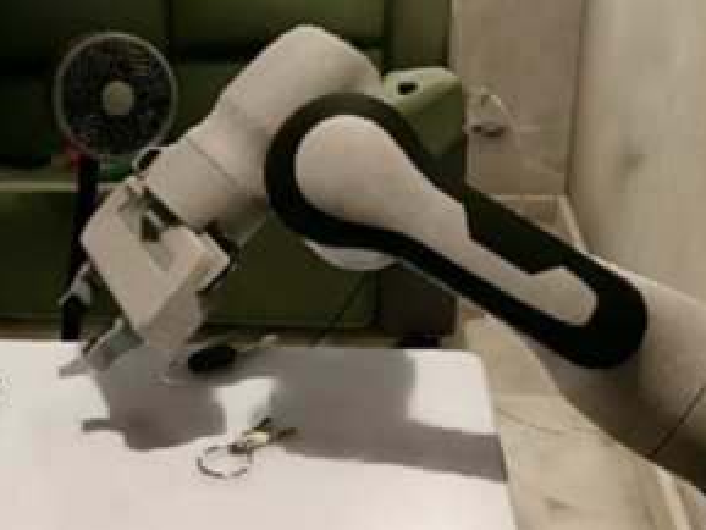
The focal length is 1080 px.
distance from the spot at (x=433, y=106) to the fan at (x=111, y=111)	0.69 m.
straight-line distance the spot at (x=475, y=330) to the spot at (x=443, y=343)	0.11 m.
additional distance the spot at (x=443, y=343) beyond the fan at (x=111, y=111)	0.52 m.
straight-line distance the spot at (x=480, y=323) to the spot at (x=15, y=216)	1.16 m.
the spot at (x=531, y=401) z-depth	2.36 m.
